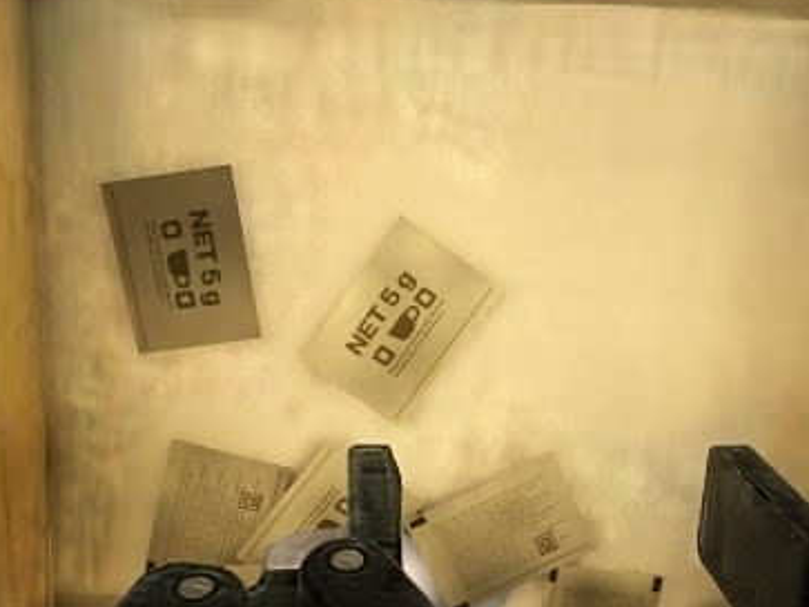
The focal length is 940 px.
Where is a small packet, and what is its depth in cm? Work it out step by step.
Location: (195, 507)
Endpoints: (158, 505), (257, 527)
Apparent size = √((257 - 158)² + (527 - 505)²) = 101 px
Actual size ≈ 3.9 cm
Depth = focal length · actual size / apparent size = 940 · 3.9 / 101 = 36.3 cm
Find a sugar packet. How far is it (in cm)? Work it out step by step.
Location: (426, 322)
Endpoints: (351, 394), (452, 250)
Apparent size = √((452 - 351)² + (394 - 250)²) = 176 px
Actual size ≈ 6.4 cm
Depth = focal length · actual size / apparent size = 940 · 6.4 / 176 = 34.2 cm
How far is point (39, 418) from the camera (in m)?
0.34
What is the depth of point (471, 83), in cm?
31.1
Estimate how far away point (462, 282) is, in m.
0.33
